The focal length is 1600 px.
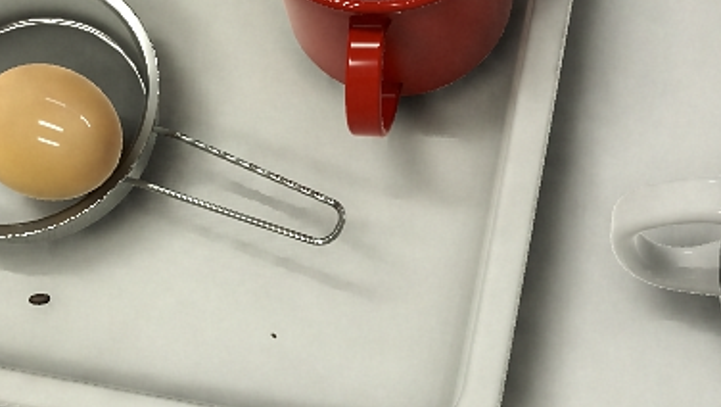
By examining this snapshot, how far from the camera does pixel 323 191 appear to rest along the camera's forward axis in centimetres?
55.6

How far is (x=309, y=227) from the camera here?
55.2 cm

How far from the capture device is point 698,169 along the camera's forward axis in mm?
550

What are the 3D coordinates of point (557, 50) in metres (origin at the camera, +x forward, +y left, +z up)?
(0.537, -0.066, 0.051)

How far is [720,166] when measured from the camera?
0.550 metres

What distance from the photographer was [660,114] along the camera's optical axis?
55.9 cm

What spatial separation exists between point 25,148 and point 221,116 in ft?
0.256

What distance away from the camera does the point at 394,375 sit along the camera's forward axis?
0.531 meters

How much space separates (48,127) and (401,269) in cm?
12.6

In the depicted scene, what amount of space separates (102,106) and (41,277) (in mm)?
68

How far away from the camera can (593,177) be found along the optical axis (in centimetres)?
55.3

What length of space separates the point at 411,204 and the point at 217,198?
0.068 meters

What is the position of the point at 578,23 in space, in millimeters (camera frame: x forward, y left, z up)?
(573, -78, 64)

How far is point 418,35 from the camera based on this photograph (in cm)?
51.6
